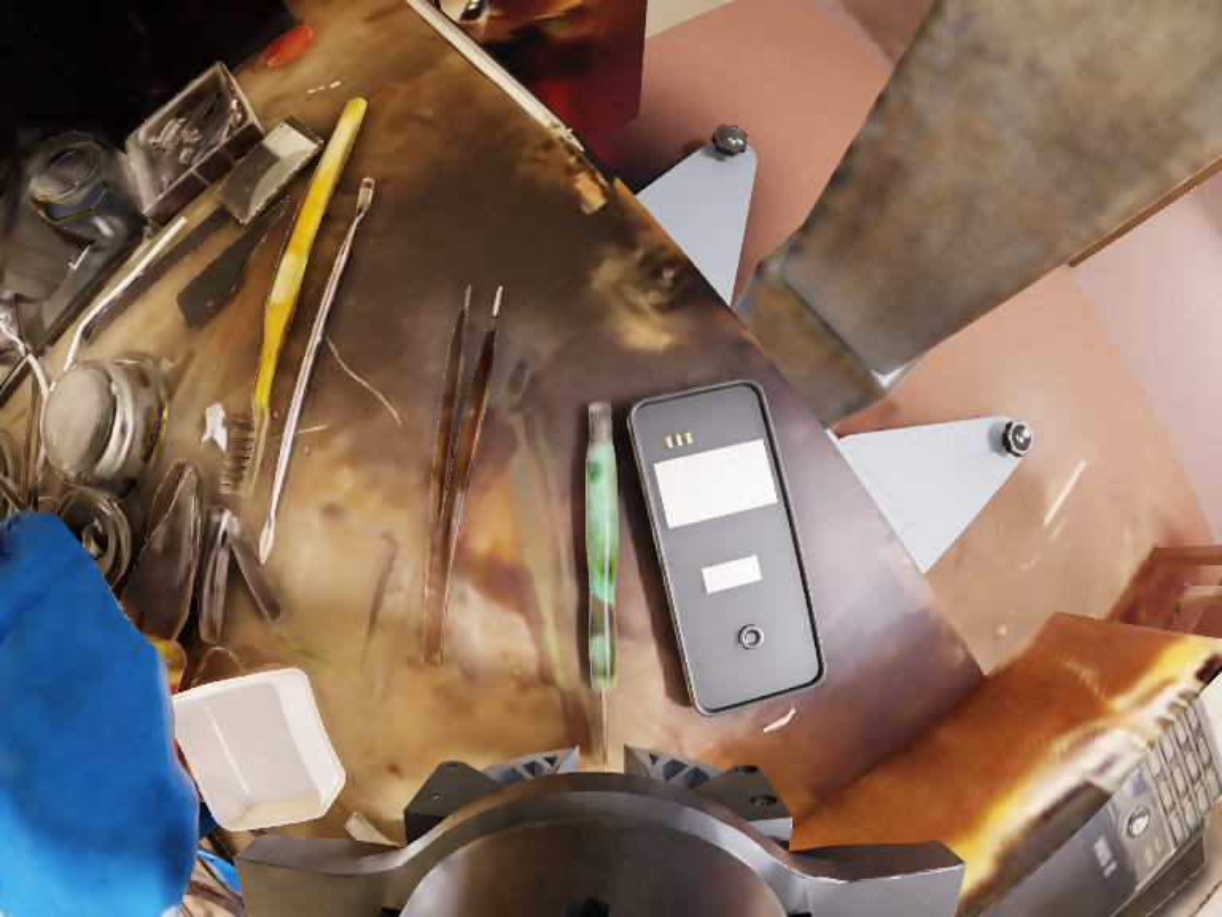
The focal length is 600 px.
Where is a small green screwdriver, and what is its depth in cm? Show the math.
Pixel: (595, 460)
Endpoints: (602, 401), (602, 741)
Apparent span = 741 - 401 = 340 px
True span ~ 12.2 cm
Distance from the camera = focal length * true span / apparent span = 600 * 12.2 / 340 = 21.5 cm
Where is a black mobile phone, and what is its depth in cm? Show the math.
Pixel: (712, 554)
Endpoints: (692, 388), (764, 703)
Apparent span = sqrt((764 - 692)**2 + (703 - 388)**2) = 323 px
True span ~ 11.6 cm
Distance from the camera = focal length * true span / apparent span = 600 * 11.6 / 323 = 21.5 cm
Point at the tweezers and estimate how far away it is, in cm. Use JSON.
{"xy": [447, 522], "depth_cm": 21.1}
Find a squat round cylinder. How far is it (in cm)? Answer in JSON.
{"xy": [110, 411], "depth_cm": 19.3}
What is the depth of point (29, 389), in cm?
22.2
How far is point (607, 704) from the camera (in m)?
0.21
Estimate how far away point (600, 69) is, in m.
0.85
